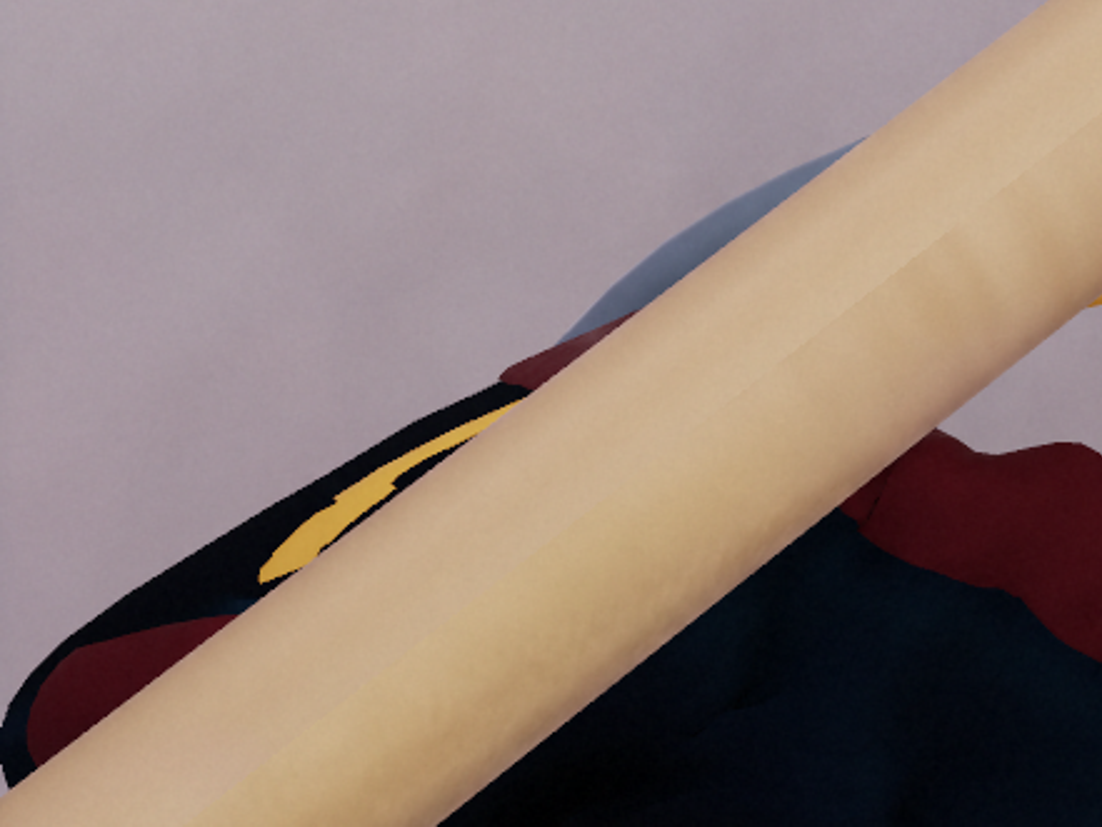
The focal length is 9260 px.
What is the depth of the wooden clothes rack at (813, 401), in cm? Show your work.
Physical size ≈ 2.6 cm
Opposite edges: (857, 145), (1020, 359)
Apparent size = √((1020 − 857)² + (359 − 145)²) = 269 px
Depth = focal length × physical size ÷ apparent size = 9260 × 2.6 ÷ 269 = 89.5 cm
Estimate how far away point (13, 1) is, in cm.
114.3
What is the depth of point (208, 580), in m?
1.07
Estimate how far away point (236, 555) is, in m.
1.07
